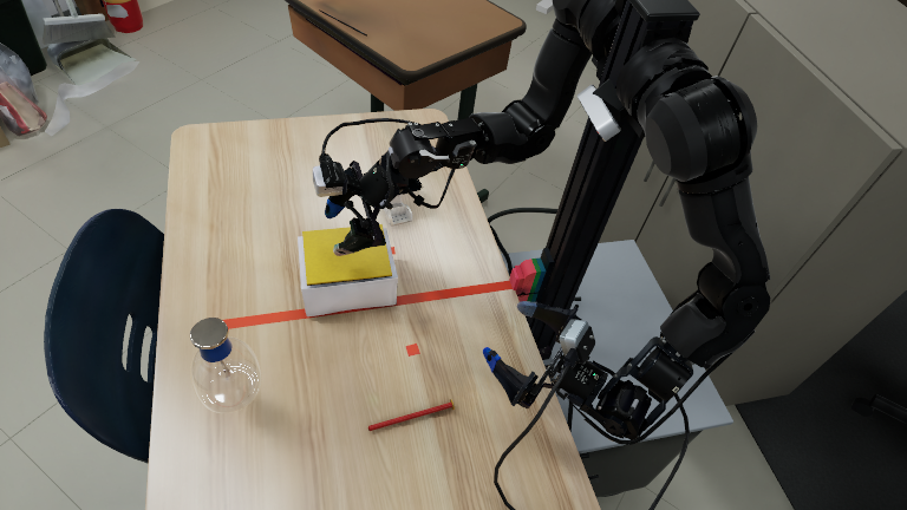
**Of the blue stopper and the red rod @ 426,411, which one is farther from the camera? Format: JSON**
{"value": "red rod"}

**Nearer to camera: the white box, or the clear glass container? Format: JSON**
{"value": "clear glass container"}

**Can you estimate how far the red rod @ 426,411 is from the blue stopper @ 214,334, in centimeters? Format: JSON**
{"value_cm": 32.7}

